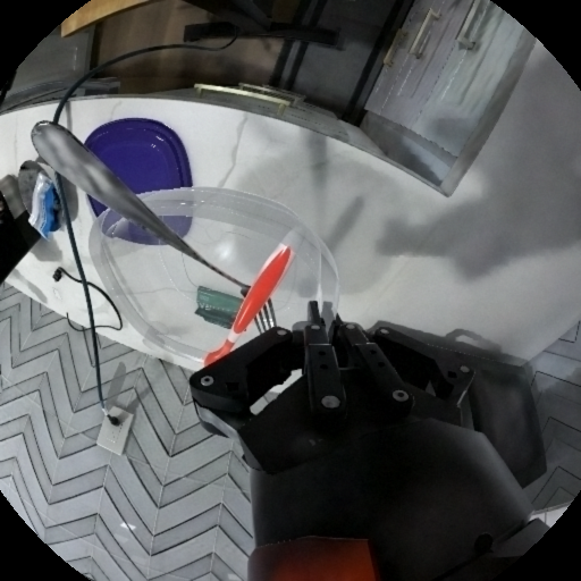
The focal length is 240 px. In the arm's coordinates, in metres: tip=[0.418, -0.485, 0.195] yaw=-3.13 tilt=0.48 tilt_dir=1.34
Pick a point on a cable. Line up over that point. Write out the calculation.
Cable: pixel (81, 271)
Spot straight below the gripper: (321, 222)
Offset right in the image ≈ -0.349 m
Offset up in the image ≈ -0.065 m
Image right, in the arm's axes = (cos(yaw), sin(yaw)) = (cos(-3.13), sin(-3.13)) = (-1.000, -0.012)
Image up, in the arm's axes = (-sin(yaw), cos(yaw)) = (0.012, -1.000)
Move = offset right · image right + offset up · image up = -0.349 · (-1.000, -0.012) + (-0.065) · (0.012, -1.000) = (0.348, 0.069) m
Goal = tip + move = (0.418, -0.485) + (0.348, 0.069) = (0.766, -0.416) m
Length of the move = √(0.348² + 0.069²) = 0.355 m
Lined up to begin with (within 0.02 m)? 0.355 ≥ 0.02, so no
